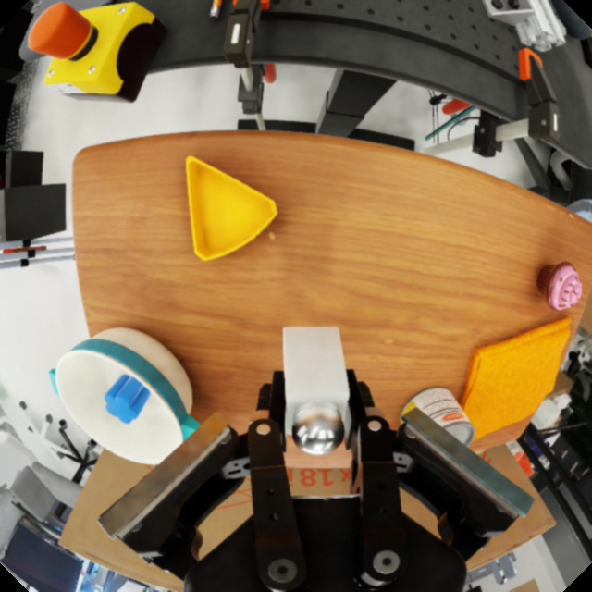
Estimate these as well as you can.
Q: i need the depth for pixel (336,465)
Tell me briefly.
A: Around 28.9 cm.
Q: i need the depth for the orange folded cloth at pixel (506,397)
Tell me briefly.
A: Around 24.7 cm.
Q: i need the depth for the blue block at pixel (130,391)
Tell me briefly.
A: Around 21.4 cm.
